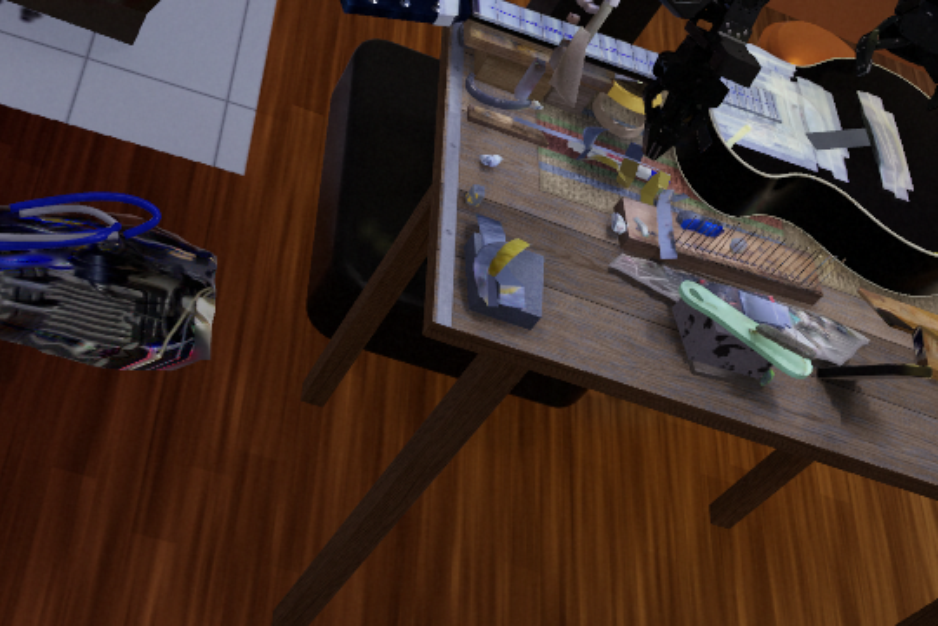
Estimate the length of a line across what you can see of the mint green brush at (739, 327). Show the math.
Real span ≈ 18.2 cm
Opposite edges: (679, 294), (811, 367)
Span in pixels = sqrt((811 - 679)^2 + (367 - 294)^2) = 151 px
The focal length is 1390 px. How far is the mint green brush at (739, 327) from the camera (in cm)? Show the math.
Depth = focal length * real span / span in pixels = 1390 * 18.2 / 151 = 167.5 cm
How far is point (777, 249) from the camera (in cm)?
187.2
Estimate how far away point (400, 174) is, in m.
2.626
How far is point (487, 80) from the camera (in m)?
1.864
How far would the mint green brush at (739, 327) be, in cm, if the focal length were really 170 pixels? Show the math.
Depth = focal length * real span / span in pixels = 170 * 18.2 / 151 = 20.5 cm
